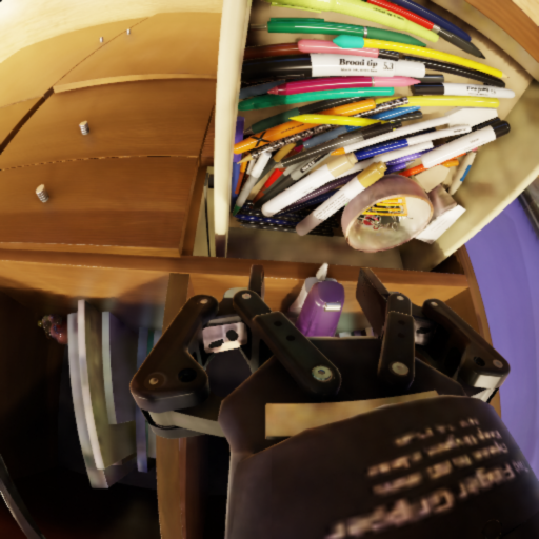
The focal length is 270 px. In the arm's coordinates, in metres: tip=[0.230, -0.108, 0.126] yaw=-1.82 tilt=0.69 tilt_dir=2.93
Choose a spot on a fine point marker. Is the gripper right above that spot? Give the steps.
Fine point marker: pixel (450, 87)
Going straight down, the gripper lands at: (293, 136)
Gap right in the picture ≈ 0.133 m
Gap up in the picture ≈ 0.090 m
Picture right, in the arm's axes = (cos(yaw), sin(yaw)) = (cos(-1.82), sin(-1.82)) = (-0.247, -0.969)
Picture up, in the arm's axes = (-sin(yaw), cos(yaw)) = (0.969, -0.247)
Move = gap right × picture right + gap up × picture up = 0.133 × (-0.247, -0.969) + 0.090 × (0.969, -0.247) = (0.054, -0.151) m
Target = tip + move = (0.230, -0.108) + (0.054, -0.151) = (0.284, -0.259) m
Distance to move = √(0.054² + (-0.151)²) = 0.160 m
Lined up (within 0.02 m)? 0.160 ≥ 0.02, so no
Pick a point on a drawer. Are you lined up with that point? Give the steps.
Drawer: pixel (83, 115)
Going straight down, the gripper lands at: (293, 136)
Gap right in the picture ≈ -0.305 m
Gap up in the picture ≈ -0.011 m (measured in the arm's xy plane; from this camera angle, the point appears above the landing spot)
Picture right, in the arm's axes = (cos(yaw), sin(yaw)) = (cos(-1.82), sin(-1.82)) = (-0.247, -0.969)
Picture up, in the arm's axes = (-sin(yaw), cos(yaw)) = (0.969, -0.247)
Move = gap right × picture right + gap up × picture up = -0.305 × (-0.247, -0.969) + (-0.011) × (0.969, -0.247) = (0.065, 0.298) m
Target = tip + move = (0.230, -0.108) + (0.065, 0.298) = (0.295, 0.190) m
Distance to move = √(0.065² + 0.298²) = 0.305 m
Lined up (within 0.02 m)? 0.305 ≥ 0.02, so no
